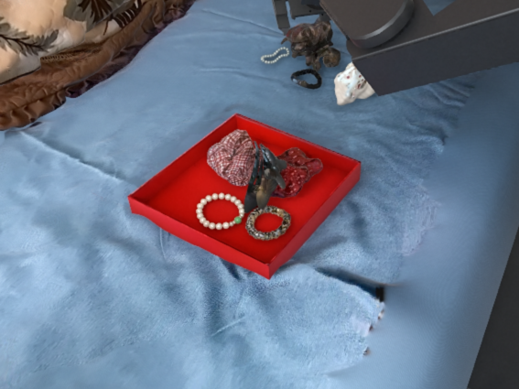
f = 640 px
Planning a pinch grasp on the leopard print hair tie at (250, 219): how wide is it (centimeters)? Answer: 5.9 cm.
The black hair tie at (297, 72) from the dark scrunchie at (308, 42), distance (centimeters)? Answer: 5.8 cm.
Need depth of the pearl bracelet at (213, 197) from the camera. Use centimeters. Answer: 92.6 cm.
